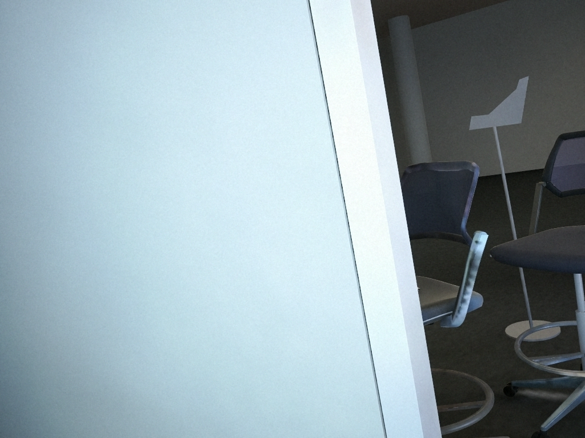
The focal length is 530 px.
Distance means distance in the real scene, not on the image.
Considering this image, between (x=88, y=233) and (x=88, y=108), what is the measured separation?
44.5 cm

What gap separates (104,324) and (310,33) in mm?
1307

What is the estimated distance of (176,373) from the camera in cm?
179.8

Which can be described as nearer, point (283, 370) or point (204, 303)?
point (283, 370)

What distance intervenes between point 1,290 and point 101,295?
67.5cm

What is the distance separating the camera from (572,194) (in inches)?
92.02

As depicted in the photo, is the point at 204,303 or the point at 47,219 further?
the point at 47,219

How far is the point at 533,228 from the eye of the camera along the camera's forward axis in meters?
2.351

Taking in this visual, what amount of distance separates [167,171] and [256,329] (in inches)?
21.63

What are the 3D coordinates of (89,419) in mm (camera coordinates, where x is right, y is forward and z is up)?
(-819, 2141, -812)

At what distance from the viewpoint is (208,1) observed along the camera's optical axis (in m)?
1.410

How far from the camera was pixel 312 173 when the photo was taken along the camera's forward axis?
1.352 metres

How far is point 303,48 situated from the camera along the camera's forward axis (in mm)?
1292

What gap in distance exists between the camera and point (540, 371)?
2.632 meters

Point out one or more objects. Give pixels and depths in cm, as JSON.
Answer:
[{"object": "dark grey chair", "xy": [426, 203], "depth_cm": 195.3}]

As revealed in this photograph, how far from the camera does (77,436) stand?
87.35 inches

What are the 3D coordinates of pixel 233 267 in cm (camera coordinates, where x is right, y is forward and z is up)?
(-17.2, 155.9, -14.2)

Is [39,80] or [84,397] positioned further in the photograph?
[84,397]
